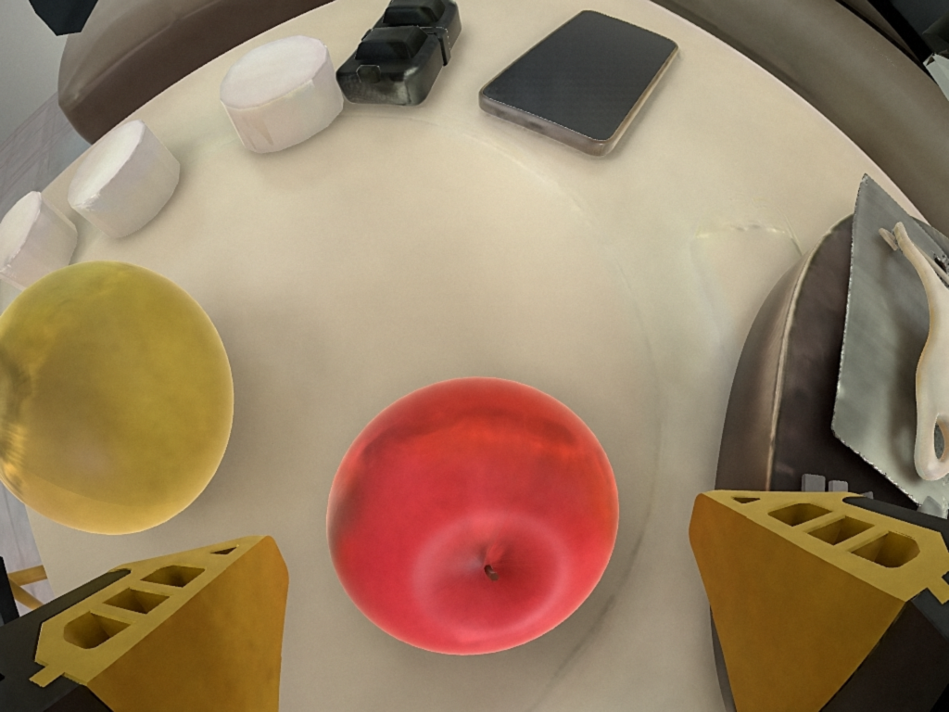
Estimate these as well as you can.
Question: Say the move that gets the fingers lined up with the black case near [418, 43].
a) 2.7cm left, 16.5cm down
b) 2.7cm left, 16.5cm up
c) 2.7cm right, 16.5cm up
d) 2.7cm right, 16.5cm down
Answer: b

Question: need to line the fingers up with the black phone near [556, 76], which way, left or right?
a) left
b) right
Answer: b

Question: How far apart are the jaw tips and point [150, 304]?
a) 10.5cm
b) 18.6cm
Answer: a

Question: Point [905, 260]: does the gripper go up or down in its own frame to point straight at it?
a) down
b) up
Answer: b

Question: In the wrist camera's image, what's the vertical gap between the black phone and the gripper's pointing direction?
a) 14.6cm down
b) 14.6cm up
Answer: b

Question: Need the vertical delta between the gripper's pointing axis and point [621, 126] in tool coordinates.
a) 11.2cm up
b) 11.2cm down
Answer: a

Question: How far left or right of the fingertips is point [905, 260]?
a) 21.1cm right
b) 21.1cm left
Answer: a

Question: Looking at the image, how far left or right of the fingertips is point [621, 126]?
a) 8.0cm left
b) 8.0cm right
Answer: b

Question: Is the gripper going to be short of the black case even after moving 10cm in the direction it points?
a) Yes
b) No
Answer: a

